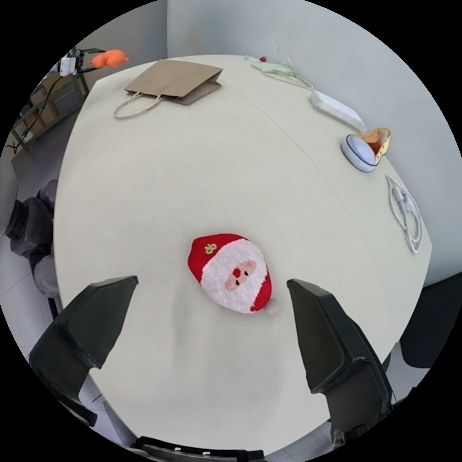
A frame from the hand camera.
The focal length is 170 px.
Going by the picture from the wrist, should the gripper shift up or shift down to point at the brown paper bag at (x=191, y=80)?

To line up on the brown paper bag at (x=191, y=80), the camera view shows the gripper should go up.

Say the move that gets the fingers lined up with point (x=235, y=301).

For the TCP to aim directly at point (x=235, y=301), the required in-plane correction is 0.6 in to the right and 1.4 in down.

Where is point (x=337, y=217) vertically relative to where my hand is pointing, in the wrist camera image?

From the hand camera's perspective, point (x=337, y=217) is offset from the gripper centerline by 0.1 in up.

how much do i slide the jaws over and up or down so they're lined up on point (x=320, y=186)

Along its own axes, the gripper should go toward point (x=320, y=186) by 5.7 in to the right and 1.6 in up.

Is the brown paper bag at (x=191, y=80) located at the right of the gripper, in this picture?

No.

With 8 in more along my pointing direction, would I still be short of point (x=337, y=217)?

No.

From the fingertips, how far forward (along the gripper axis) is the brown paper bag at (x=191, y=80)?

The fingertips would draw level with the brown paper bag at (x=191, y=80) after a forward move of 10.6 in.

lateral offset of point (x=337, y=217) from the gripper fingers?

The left/right displacement of point (x=337, y=217) relative to the tool tip is 6.3 in to the right.

